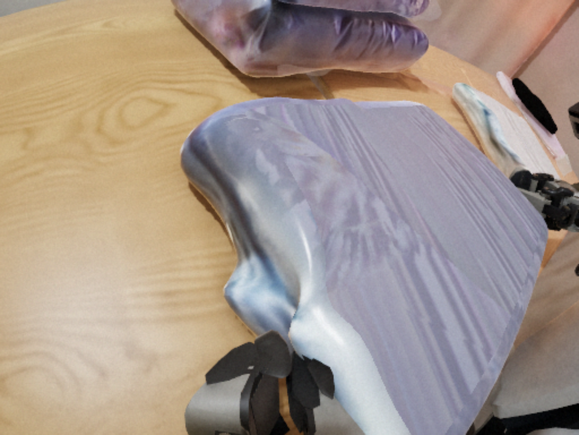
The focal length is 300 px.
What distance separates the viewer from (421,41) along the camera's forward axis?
320mm

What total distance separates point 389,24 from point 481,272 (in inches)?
11.49

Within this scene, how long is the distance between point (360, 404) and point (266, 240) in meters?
0.078

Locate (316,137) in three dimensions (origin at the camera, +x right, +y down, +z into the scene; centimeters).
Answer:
(1.5, -4.4, 16.0)

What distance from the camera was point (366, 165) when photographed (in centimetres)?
16.6

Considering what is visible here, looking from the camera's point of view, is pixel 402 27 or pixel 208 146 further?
pixel 402 27

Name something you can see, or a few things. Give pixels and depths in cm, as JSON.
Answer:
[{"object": "lavender-grey packet", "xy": [309, 216], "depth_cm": 12.1}, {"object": "folded black cloth", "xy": [537, 107], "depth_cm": 71.5}]

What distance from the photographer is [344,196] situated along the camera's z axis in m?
0.141

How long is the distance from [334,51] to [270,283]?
0.258 m

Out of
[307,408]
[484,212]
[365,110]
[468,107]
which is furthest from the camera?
[468,107]

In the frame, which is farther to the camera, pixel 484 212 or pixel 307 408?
pixel 484 212

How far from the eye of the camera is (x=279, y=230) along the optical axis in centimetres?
12.1

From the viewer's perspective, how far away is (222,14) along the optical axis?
0.225 meters

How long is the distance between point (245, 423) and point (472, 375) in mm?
106

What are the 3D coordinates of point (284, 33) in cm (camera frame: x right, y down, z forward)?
(-0.4, -15.7, 21.9)

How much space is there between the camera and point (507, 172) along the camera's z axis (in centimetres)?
34.4

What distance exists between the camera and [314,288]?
11.0 cm

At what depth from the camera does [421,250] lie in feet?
0.461
